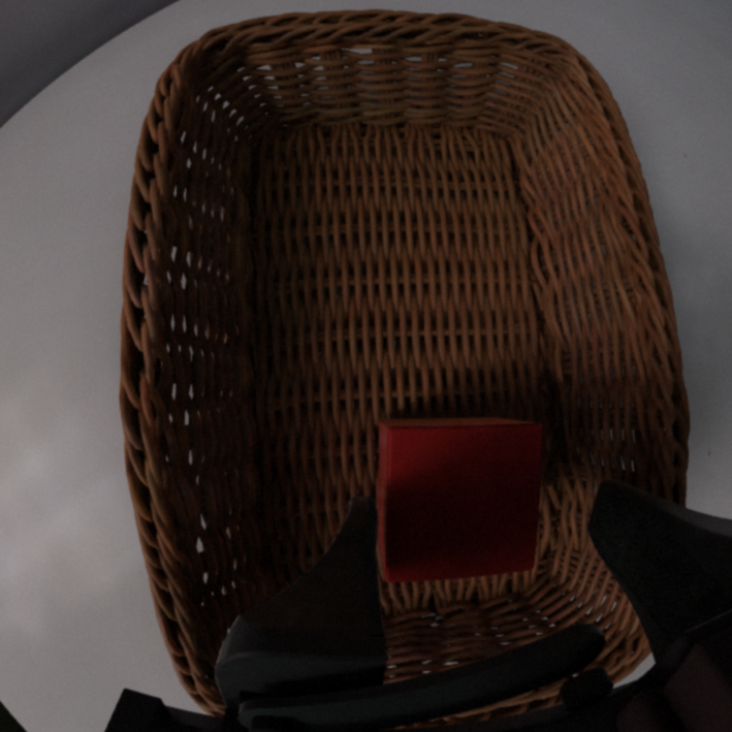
The point at (40, 650) — depth?
=> 16.2cm
Give me the range from the camera to the point at (1, 300).
=> 17.5cm
Along the viewing direction, how far away is the red cube at pixel (450, 486)?
=> 11.7cm
Kindly provide the distance between the point at (1, 300) and the point at (117, 678).
=> 24.3cm
Now find how far the red cube at pixel (450, 486) is from the point at (40, 650).
=> 29.1cm
What is the depth value of the point at (160, 498)?
=> 10.9cm
Find the depth of the point at (117, 678).
=> 16.5cm
